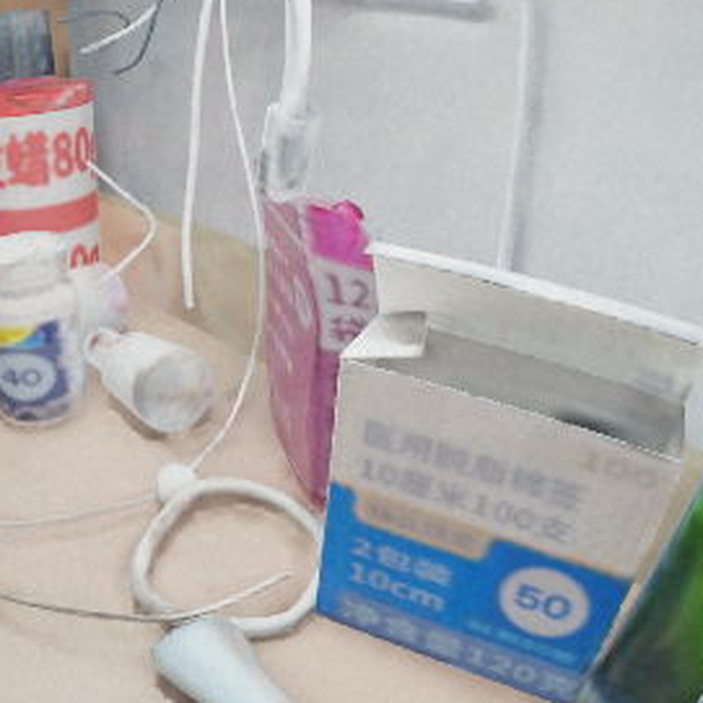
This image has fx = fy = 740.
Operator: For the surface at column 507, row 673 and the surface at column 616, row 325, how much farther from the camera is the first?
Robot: Around 0.038 m, I think.
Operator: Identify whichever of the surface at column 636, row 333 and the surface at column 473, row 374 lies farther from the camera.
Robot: Probably the surface at column 473, row 374.
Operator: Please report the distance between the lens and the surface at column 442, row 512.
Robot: 0.260 m, roughly.
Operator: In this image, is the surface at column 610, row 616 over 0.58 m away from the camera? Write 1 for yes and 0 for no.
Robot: 0
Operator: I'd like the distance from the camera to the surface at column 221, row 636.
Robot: Its depth is about 0.269 m.
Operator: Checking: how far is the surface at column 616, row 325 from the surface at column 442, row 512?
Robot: Straight line: 0.089 m.
